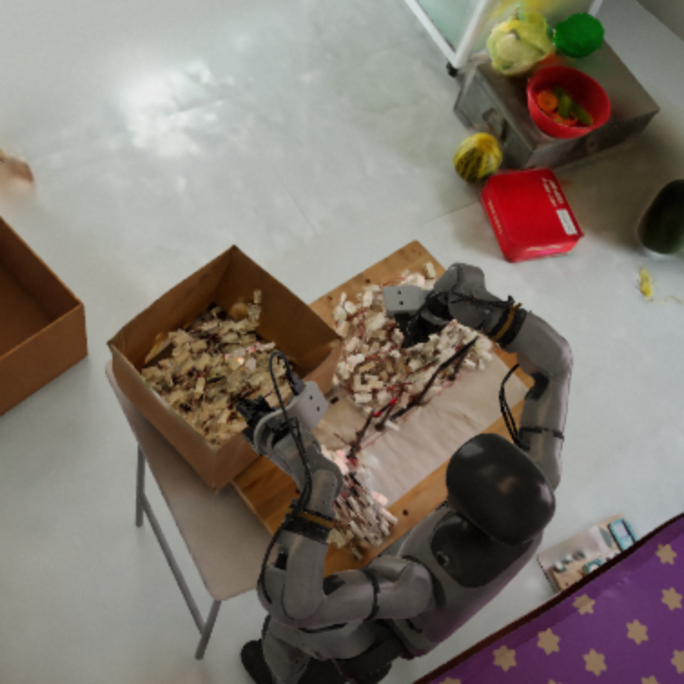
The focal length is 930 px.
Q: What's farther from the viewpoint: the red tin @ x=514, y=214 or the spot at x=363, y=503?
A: Probably the red tin @ x=514, y=214.
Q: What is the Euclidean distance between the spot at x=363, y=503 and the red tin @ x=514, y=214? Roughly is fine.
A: That's roughly 1.7 meters.
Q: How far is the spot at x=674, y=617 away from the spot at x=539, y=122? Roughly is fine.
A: Straight line: 1.6 meters.
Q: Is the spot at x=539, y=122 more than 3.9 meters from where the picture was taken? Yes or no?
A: No
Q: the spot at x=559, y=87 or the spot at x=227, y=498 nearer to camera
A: The spot at x=227, y=498.
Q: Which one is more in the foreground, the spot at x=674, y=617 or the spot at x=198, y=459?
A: The spot at x=198, y=459 is nearer the lens.
